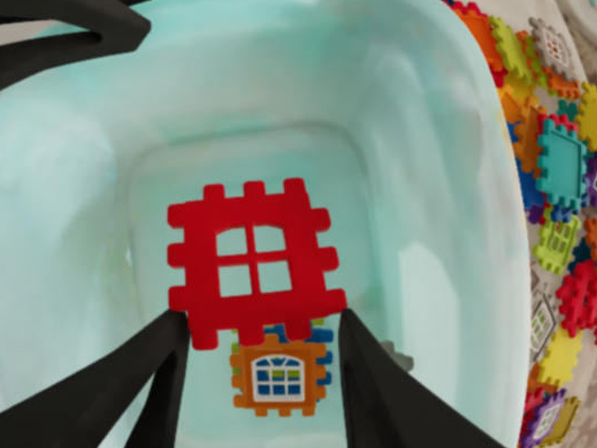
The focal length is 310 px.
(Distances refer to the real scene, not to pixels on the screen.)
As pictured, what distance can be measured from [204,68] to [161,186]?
9.9 centimetres

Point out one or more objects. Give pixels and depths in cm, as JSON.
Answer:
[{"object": "orange waffle block", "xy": [562, 88], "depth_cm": 17.6}, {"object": "red waffle block", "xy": [206, 224], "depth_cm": 10.0}, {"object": "grey waffle block", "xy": [541, 299], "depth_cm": 18.2}]

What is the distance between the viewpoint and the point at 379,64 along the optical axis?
0.355 feet

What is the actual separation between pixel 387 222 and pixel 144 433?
5.72 inches

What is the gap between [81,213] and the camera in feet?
0.454

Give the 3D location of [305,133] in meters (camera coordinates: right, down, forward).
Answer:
(0.004, -0.057, 0.191)

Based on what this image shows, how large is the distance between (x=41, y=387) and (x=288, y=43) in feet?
0.557

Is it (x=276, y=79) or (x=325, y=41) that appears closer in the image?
(x=325, y=41)

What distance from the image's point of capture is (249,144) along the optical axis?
19.0cm

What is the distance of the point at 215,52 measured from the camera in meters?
0.102

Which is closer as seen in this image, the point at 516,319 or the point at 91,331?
the point at 516,319

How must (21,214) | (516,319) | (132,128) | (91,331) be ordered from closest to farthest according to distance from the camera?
1. (516,319)
2. (21,214)
3. (91,331)
4. (132,128)

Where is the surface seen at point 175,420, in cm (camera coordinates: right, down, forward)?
(-3.8, 6.3, 8.1)

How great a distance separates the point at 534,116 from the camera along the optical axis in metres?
0.171

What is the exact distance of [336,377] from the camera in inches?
7.33

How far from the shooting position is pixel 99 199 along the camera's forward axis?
157 mm

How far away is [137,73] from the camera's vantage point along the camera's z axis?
0.339 ft
